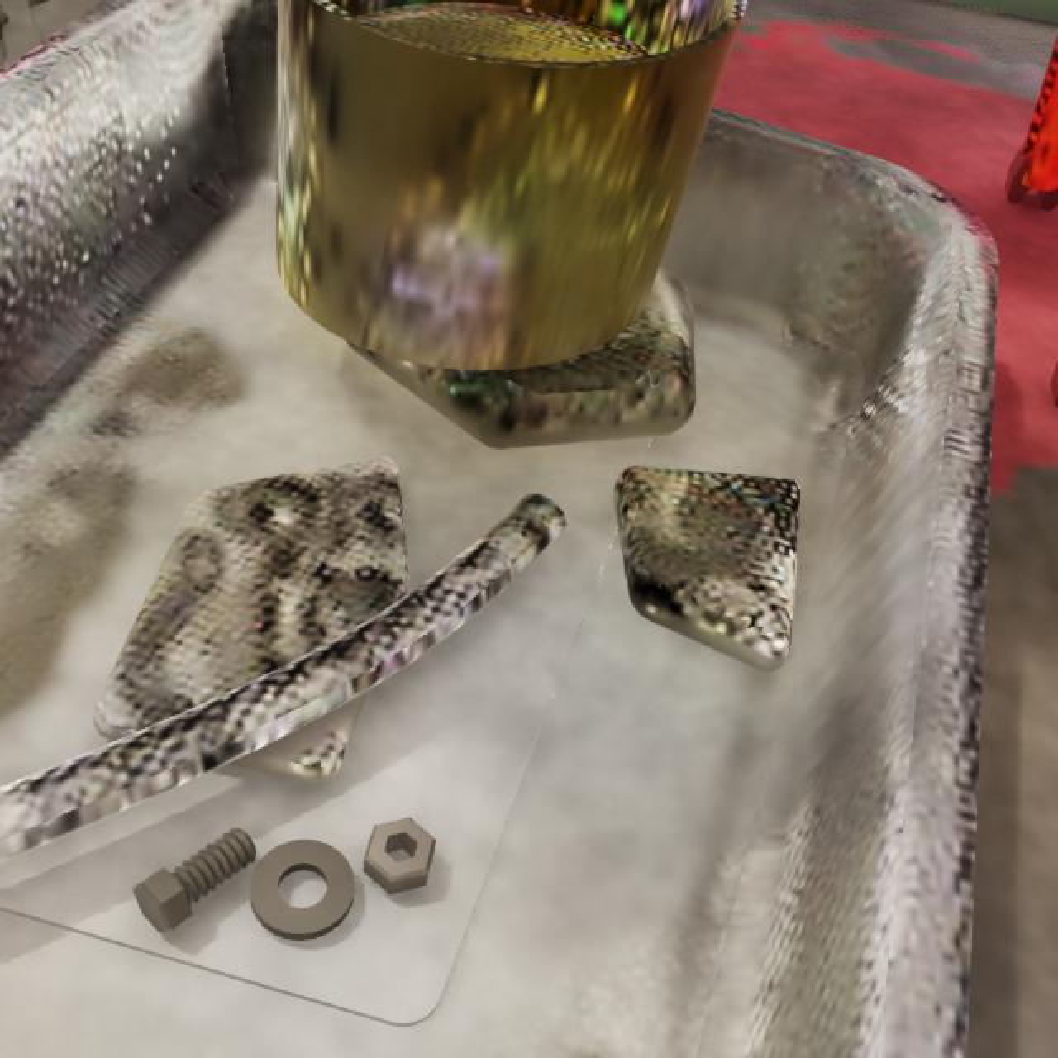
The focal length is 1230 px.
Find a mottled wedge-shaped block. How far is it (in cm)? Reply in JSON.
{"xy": [711, 594], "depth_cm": 21.9}
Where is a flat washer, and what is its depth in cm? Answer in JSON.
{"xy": [331, 858], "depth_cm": 18.3}
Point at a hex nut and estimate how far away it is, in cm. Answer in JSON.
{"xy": [415, 843], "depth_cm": 18.4}
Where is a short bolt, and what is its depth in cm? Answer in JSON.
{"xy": [164, 895], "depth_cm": 16.9}
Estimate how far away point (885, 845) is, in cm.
16.4
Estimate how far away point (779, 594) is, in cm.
22.2
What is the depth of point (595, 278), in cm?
22.6
